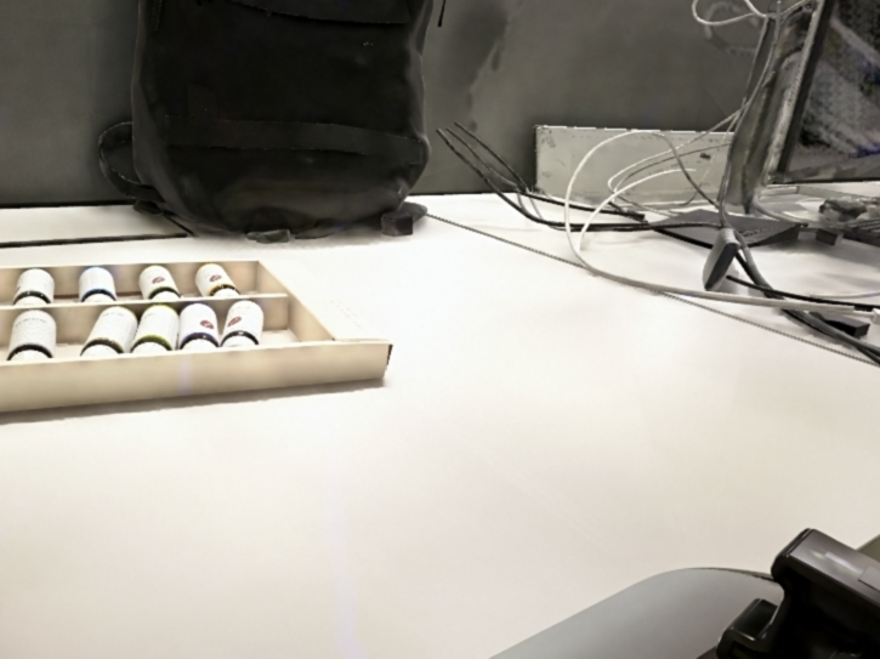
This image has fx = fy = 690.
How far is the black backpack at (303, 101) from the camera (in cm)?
81.2
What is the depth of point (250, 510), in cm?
28.5
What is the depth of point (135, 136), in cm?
75.3
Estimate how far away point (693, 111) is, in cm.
140.7
